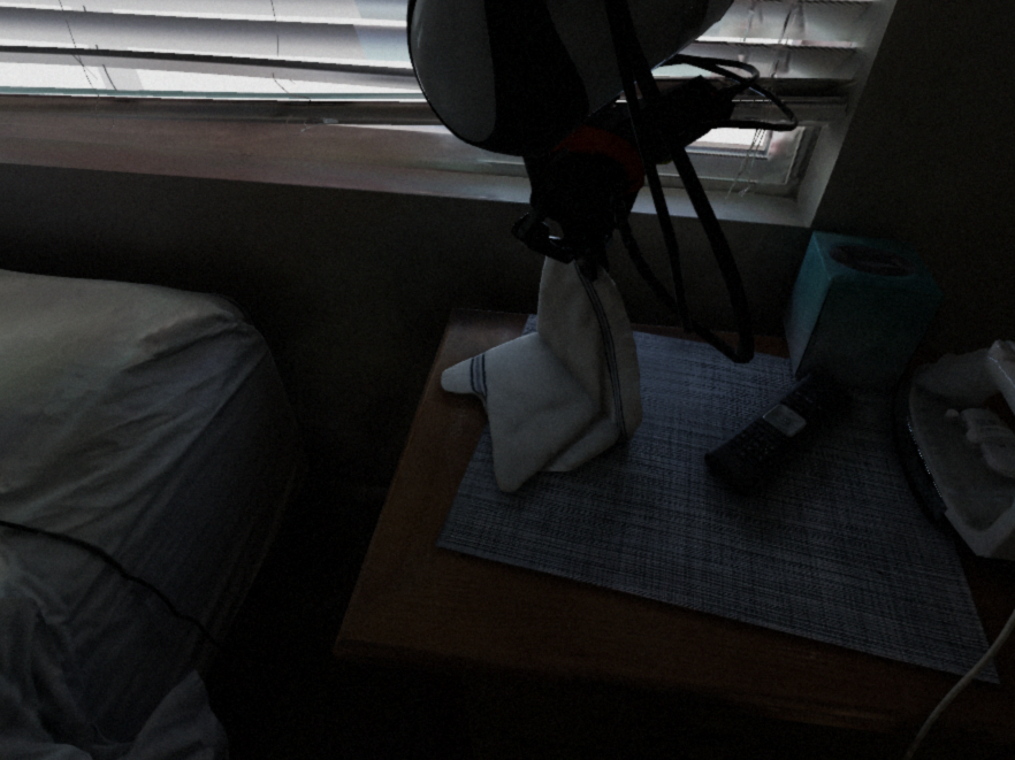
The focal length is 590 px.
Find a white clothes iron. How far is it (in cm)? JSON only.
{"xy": [979, 500], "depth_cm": 49.9}
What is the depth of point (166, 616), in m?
0.617
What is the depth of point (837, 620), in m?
0.474
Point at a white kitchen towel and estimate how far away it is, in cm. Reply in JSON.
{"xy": [550, 388], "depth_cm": 65.0}
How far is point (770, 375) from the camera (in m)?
0.684
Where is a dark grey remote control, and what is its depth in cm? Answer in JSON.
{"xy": [801, 421], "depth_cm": 60.1}
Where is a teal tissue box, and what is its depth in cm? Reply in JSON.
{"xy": [838, 312], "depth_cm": 62.1}
